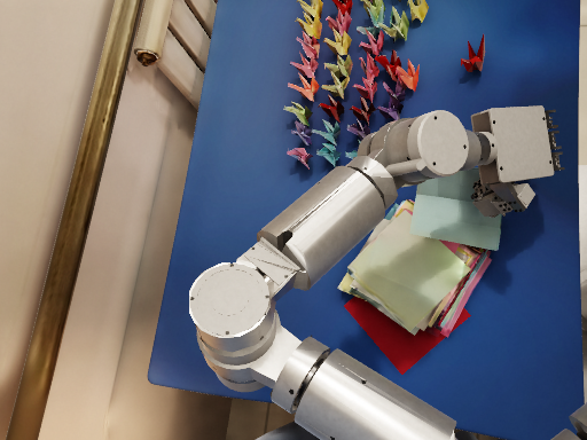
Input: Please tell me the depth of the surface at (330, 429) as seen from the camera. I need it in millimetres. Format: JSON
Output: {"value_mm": 457}
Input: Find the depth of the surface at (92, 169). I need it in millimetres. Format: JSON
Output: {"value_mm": 800}
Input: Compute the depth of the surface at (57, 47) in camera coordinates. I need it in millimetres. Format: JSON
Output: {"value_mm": 797}
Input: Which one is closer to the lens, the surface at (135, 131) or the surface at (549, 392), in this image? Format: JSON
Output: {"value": "surface at (549, 392)"}
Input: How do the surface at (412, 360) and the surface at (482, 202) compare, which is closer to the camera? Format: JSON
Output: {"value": "surface at (482, 202)"}
